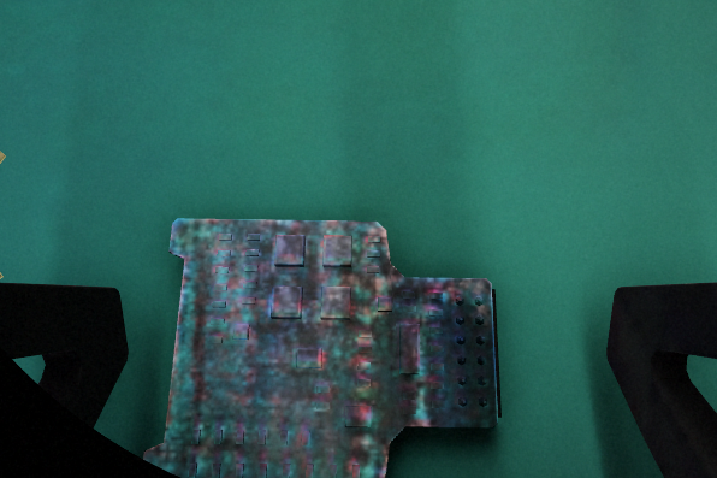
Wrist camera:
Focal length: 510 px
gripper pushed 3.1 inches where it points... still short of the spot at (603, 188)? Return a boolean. false
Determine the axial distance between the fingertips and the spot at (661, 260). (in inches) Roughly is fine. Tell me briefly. About 1 inch, forward only.
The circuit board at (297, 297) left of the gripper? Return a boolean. true
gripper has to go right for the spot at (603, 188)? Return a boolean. true
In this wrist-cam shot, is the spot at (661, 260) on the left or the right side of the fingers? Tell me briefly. Right, judging by the image.
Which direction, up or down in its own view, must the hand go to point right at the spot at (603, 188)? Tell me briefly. That's a move up.
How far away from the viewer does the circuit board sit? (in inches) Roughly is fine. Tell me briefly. It's about 4 inches away.
